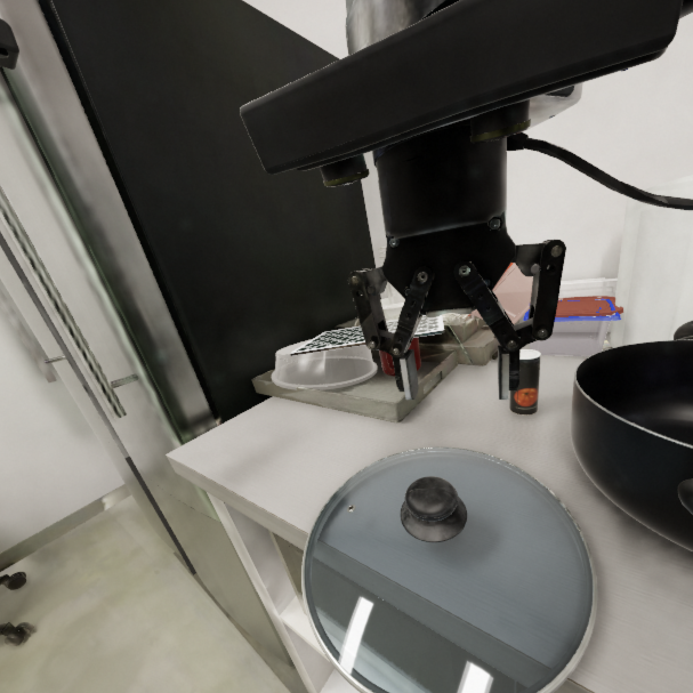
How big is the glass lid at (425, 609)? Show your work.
Actual span ≈ 22.4 cm
Edge pixels: (351, 684), (547, 488)
Span in the image = sqrt((547 - 351)^2 + (684 - 488)^2) = 277 px
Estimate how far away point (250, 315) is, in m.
0.675
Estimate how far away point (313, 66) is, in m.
0.751
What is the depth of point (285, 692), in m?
0.898
